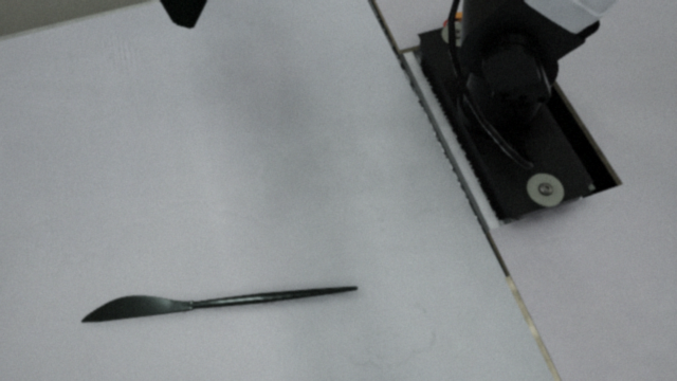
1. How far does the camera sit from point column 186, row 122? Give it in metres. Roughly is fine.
0.45 meters
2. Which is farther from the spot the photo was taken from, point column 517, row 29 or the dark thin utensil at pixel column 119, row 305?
the dark thin utensil at pixel column 119, row 305
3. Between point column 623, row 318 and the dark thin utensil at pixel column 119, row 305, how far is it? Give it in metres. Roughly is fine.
0.39 meters
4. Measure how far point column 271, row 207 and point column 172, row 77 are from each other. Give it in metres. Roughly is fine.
0.17 meters
